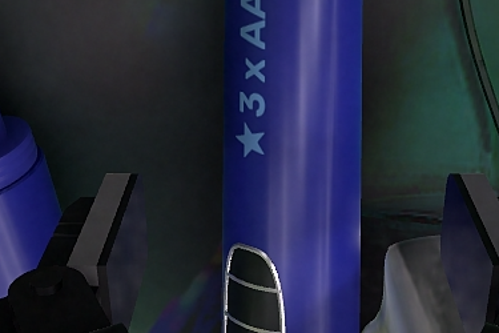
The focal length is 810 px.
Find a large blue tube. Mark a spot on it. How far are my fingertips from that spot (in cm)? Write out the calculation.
Where the fingertips would meet: at (294, 214), depth ≈ 17.1 cm
Large blue tube: at (274, 309), depth ≈ 20.3 cm
Ahead = object depth − fingertip depth = 20.3 − 17.1 = 3.2 cm
Right of the fingertips ≈ -0.4 cm
Down from the fingertips ≈ 2.6 cm
Total distance = √(ahead² + right² + down²) = √(3.2² + (-0.4)² + 2.6²) = 4.1 cm
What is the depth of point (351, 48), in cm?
18.9
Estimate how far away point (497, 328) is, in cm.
11.0
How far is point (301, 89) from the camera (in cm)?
18.5
